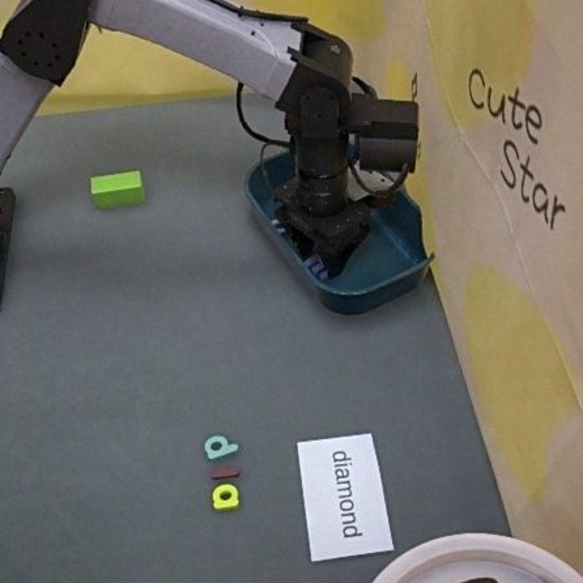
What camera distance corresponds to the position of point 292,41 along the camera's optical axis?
0.748 m

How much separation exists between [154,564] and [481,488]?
1.087 feet

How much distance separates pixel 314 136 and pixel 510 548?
44.1cm

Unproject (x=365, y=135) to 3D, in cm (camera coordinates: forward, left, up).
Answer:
(80.5, -7.5, 15.7)

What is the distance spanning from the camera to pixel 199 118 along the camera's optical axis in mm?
1185

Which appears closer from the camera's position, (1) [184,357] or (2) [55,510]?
(2) [55,510]

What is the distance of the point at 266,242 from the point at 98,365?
0.850 feet

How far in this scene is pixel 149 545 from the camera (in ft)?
2.530

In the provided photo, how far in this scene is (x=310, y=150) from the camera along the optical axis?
819 millimetres

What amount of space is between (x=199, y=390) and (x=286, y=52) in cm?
37.1

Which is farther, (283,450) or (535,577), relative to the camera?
(283,450)

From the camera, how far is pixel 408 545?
752 millimetres

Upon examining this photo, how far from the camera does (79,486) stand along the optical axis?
0.817m

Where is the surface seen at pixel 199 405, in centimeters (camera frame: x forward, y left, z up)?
(87.0, 10.0, -12.5)

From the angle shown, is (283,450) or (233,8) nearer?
(233,8)

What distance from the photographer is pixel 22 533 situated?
2.586 ft

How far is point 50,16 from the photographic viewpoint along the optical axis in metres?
0.709
